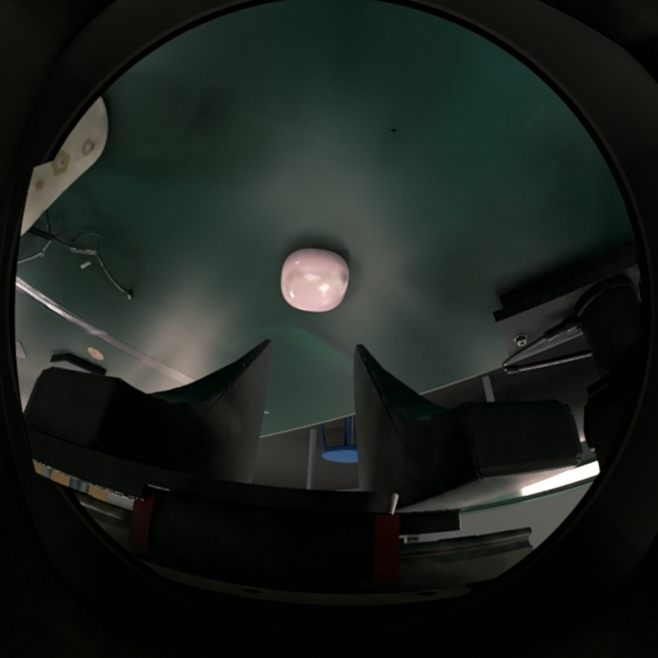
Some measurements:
Guess how far the spot at (410, 69) is from the lens.
=> roughly 11.9 centimeters
I'd like the distance from the camera to the spot at (556, 463).
=> roughly 3.2 centimeters
I need to know if the spot at (601, 354) is closer than 31 centimeters to the camera. (Y/N)
=> Y
Which one is closer up, the spot at (49, 488) or the spot at (239, 259)?
=> the spot at (49, 488)
What is the distance between the spot at (49, 488) and the spot at (466, 323), measured point to point?
=> roughly 30.8 centimeters
Checking: how far is the spot at (466, 323) from my camera right now?
=> roughly 28.2 centimeters
Quick check: how far is the spot at (239, 259) from the spot at (601, 354)?
=> roughly 28.9 centimeters
how far the spot at (379, 56) from the spot at (410, 69)
=> roughly 1.7 centimeters
